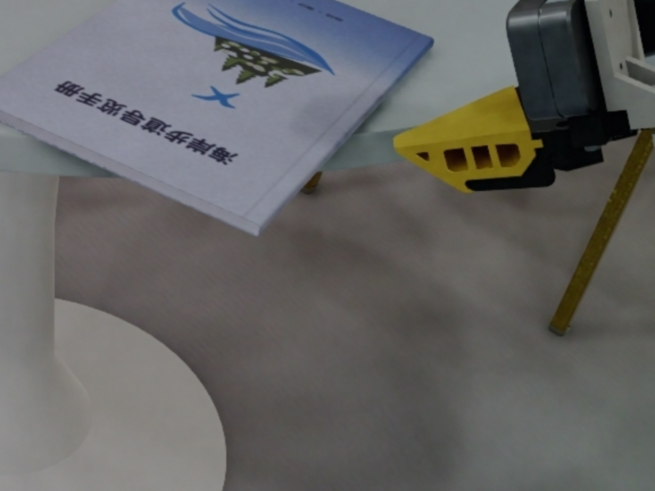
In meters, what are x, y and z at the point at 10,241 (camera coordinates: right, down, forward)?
(-0.290, -0.004, 1.169)

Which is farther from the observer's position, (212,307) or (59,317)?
(212,307)

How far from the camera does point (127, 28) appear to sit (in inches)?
24.80

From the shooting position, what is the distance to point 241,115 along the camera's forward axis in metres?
0.59

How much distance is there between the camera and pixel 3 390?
126.4 centimetres

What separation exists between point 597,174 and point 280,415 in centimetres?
80.4

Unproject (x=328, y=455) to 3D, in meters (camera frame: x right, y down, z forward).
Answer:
(0.001, 0.238, 1.456)

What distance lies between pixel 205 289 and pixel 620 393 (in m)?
0.54

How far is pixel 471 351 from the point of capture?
64.92 inches

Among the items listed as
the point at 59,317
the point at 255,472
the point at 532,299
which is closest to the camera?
the point at 255,472

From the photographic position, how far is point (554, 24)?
1.445 feet

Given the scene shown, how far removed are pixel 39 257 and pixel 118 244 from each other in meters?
0.49

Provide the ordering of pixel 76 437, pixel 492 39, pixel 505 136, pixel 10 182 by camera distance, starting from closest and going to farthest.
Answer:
1. pixel 505 136
2. pixel 492 39
3. pixel 10 182
4. pixel 76 437

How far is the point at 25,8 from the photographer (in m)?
0.64

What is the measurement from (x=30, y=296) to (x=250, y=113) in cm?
67.6

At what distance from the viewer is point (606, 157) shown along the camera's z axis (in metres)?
2.10

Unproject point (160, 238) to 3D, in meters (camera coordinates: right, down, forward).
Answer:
(-0.222, -0.010, 1.711)

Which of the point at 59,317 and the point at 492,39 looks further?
the point at 59,317

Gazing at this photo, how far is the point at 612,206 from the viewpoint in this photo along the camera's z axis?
1630 millimetres

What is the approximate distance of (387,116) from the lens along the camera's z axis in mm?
627

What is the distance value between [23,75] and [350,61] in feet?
0.55

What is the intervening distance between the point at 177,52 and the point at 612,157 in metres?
1.58

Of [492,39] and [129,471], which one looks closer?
[492,39]
